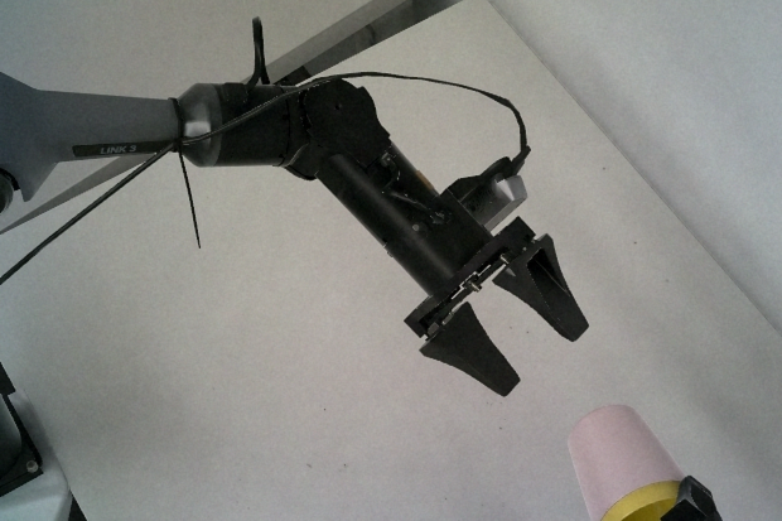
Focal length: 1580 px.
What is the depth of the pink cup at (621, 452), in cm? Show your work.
Real span ≈ 6.2 cm
Opposite edges: (576, 475), (656, 436)
Span in the image = √((656 − 576)² + (475 − 436)²) = 89 px
Distance from the camera = focal length × real span / span in the image = 1580 × 6.2 / 89 = 110.1 cm
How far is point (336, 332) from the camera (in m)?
1.409
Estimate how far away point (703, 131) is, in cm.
133.4
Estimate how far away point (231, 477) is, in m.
1.335
